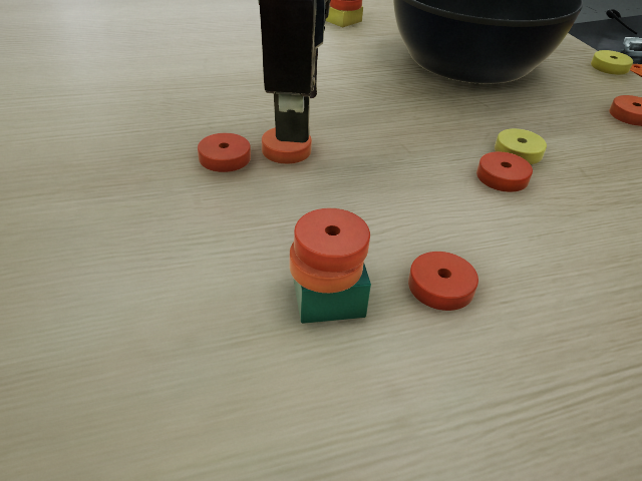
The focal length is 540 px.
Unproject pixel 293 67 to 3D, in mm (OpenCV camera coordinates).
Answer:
(-15, -93, 292)

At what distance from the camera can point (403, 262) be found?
0.313 m

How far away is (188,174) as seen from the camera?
0.369 meters

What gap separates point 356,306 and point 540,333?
95 mm

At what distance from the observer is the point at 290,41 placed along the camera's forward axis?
28.1 cm

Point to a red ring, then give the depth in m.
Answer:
(491, 166), 0.374 m

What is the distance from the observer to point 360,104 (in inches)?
18.07

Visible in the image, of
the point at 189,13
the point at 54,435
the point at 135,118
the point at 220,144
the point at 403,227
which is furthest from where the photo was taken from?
the point at 189,13

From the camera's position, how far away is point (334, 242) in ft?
0.828

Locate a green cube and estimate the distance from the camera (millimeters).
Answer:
(351, 299), 268 millimeters

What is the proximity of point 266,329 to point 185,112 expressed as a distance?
234 millimetres

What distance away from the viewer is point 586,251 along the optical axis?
0.328 m

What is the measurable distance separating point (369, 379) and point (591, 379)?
10.5cm

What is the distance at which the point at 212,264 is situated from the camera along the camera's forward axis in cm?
30.4

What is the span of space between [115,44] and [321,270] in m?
0.401

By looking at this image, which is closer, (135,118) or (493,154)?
(493,154)

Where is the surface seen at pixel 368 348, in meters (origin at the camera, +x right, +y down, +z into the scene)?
(0.023, 0.052, 0.265)

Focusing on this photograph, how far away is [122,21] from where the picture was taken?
579 mm

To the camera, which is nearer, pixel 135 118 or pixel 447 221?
pixel 447 221
